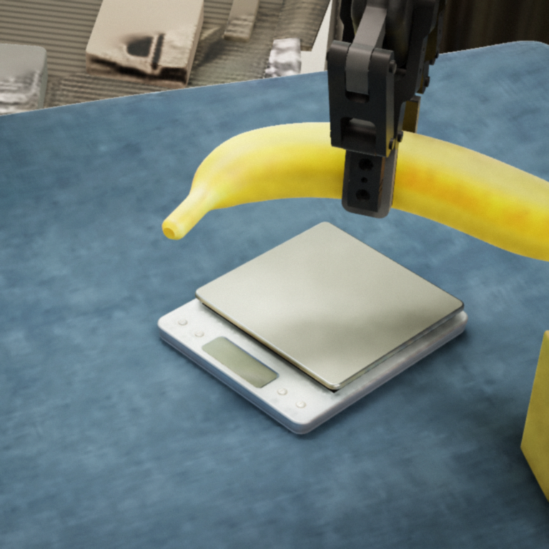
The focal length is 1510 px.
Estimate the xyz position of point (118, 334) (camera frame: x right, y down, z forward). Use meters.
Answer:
(-0.078, 0.030, 0.753)

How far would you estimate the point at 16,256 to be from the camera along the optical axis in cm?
80.3

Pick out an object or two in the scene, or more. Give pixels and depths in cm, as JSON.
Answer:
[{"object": "digital scale", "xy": [306, 341], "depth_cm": 73.0}]

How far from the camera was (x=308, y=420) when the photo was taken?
2.282ft

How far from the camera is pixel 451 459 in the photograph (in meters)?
0.692

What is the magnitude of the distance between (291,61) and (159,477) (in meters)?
0.896

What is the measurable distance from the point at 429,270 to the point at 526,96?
20.9 cm

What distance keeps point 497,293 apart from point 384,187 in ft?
0.504

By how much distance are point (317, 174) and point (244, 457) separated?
0.434 ft

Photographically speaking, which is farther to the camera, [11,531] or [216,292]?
[216,292]

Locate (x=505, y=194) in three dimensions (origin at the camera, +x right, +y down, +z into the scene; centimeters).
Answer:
(9.9, -3.4, 64.9)

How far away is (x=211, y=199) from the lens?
2.206 feet

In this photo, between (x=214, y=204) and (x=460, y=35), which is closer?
(x=214, y=204)

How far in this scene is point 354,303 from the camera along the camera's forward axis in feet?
2.480

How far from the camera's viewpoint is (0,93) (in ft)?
4.630

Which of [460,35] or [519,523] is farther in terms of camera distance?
[460,35]

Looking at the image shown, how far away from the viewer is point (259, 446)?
69.3 cm

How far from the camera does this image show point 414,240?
0.832 meters
